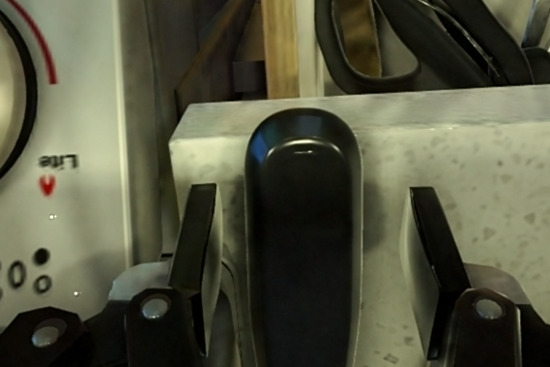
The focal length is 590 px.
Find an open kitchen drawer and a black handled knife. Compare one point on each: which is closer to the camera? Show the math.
Open kitchen drawer: at (276, 8), depth ≈ 21.4 cm
Black handled knife: at (287, 290), depth ≈ 15.5 cm
Compare the depths: 15.5 < 21.4
Answer: black handled knife
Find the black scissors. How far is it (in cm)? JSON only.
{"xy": [443, 64], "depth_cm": 26.1}
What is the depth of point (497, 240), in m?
0.170
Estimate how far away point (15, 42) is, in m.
0.136
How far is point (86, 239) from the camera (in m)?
0.142
